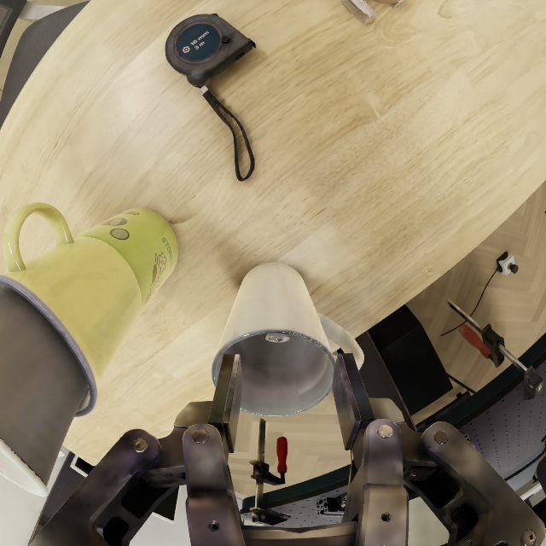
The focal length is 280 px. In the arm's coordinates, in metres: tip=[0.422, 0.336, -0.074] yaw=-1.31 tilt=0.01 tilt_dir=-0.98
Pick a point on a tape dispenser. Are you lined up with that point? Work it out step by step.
Tape dispenser: at (367, 14)
Going straight down, the gripper lands at: (285, 341)
Gap right in the image ≈ 0.079 m
Gap up in the image ≈ 0.235 m
Image right, in the arm's axes = (cos(yaw), sin(yaw)) = (cos(-1.31), sin(-1.31)) = (0.258, -0.966)
Image up, in the arm's axes = (-sin(yaw), cos(yaw)) = (0.966, 0.258)
Move = gap right × image right + gap up × image up = 0.079 × (0.258, -0.966) + 0.235 × (0.966, 0.258) = (0.247, -0.016) m
New position = tip + move = (0.422, 0.336) + (0.247, -0.016) = (0.669, 0.320) m
Length of the move = √(0.247² + (-0.016)²) = 0.248 m
Lined up (within 0.02 m)? 0.248 ≥ 0.02, so no
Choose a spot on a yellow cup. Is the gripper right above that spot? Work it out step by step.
Yellow cup: at (72, 292)
Going straight down, the gripper lands at: (285, 341)
Gap right in the image ≈ -0.107 m
Gap up in the image ≈ 0.032 m
Image right, in the arm's axes = (cos(yaw), sin(yaw)) = (cos(-1.31), sin(-1.31)) = (0.258, -0.966)
Image up, in the arm's axes = (-sin(yaw), cos(yaw)) = (0.966, 0.258)
Move = gap right × image right + gap up × image up = -0.107 × (0.258, -0.966) + 0.032 × (0.966, 0.258) = (0.003, 0.112) m
New position = tip + move = (0.422, 0.336) + (0.003, 0.112) = (0.425, 0.448) m
Length of the move = √(0.003² + 0.112²) = 0.112 m
Lined up (within 0.02 m)? 0.112 ≥ 0.02, so no
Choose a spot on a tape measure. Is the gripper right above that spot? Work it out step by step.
Tape measure: at (192, 44)
Going straight down, the gripper lands at: (285, 341)
Gap right in the image ≈ -0.070 m
Gap up in the image ≈ 0.190 m
Image right, in the arm's axes = (cos(yaw), sin(yaw)) = (cos(-1.31), sin(-1.31)) = (0.258, -0.966)
Image up, in the arm's axes = (-sin(yaw), cos(yaw)) = (0.966, 0.258)
Move = gap right × image right + gap up × image up = -0.070 × (0.258, -0.966) + 0.190 × (0.966, 0.258) = (0.165, 0.117) m
New position = tip + move = (0.422, 0.336) + (0.165, 0.117) = (0.587, 0.453) m
Length of the move = √(0.165² + 0.117²) = 0.202 m
Lined up (within 0.02 m)? 0.202 ≥ 0.02, so no
